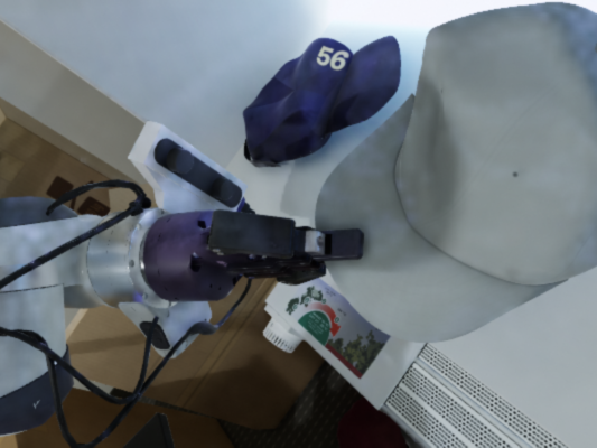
Looking at the navy baseball cap at <301, 98> and the grey cap at <460, 205>, what sits nearer the lens is the grey cap.
The estimated depth of pixel <320, 343> from the camera is thirty-two inches.
Comparing pixel <40, 409> with pixel <0, 142>, the object at greater depth is pixel <0, 142>.
The distance from the camera to pixel <48, 395> comes out to sixteen inches.
